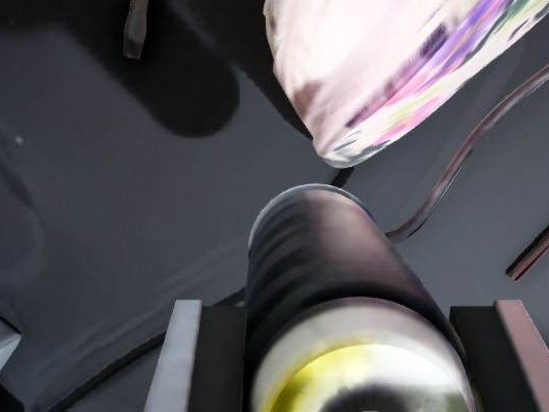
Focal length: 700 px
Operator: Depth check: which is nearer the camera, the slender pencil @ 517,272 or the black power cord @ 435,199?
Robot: From the camera's viewpoint, the closer of the slender pencil @ 517,272 and the black power cord @ 435,199 is the black power cord.
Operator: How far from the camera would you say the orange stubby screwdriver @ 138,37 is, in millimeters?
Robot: Looking through the camera, the orange stubby screwdriver @ 138,37 is about 296 mm away.
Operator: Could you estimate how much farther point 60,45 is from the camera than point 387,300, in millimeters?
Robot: Point 60,45 is farther from the camera than point 387,300 by 205 mm.
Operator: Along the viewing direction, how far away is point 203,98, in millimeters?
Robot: Point 203,98 lies at roughly 308 mm from the camera.
